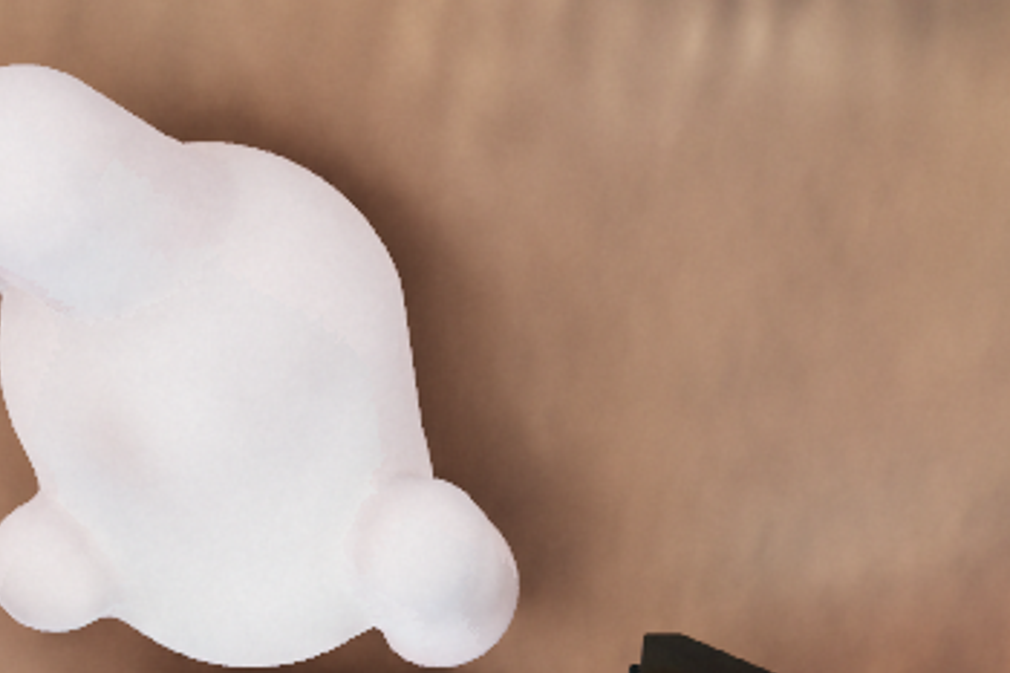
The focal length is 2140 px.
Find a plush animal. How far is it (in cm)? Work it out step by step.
Position in the image: (295, 454)
Endpoints: (32, 464), (399, 280)
Span in pixels = √((399 - 32)² + (464 - 280)²) = 411 px
Physical span ≈ 2.9 cm
Depth = focal length × physical span / span in pixels = 2140 × 2.9 / 411 = 15.1 cm
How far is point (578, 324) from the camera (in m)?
0.172
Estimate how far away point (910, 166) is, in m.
0.165
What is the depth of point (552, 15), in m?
0.159
